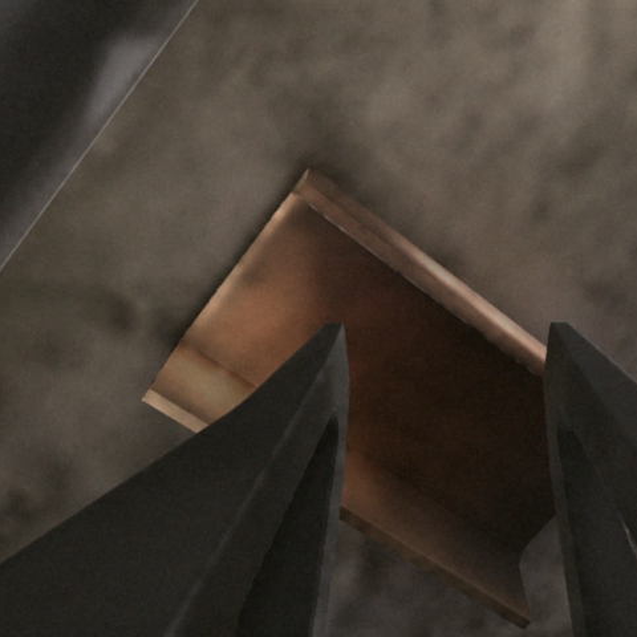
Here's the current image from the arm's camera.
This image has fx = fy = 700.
Prompt: Say whether pixel (470, 93) is less than 0.05 metres from the pincer tips. Yes or no?
Response: No.

Prompt: If you want to line up with pixel (81, 374), is it a left or a right move? Reply in plain English.
Response: Going by the photo, left.

Prompt: Which direction, left or right, aligns the end effector with pixel (239, 268)? Reply in plain English.
Response: Left.

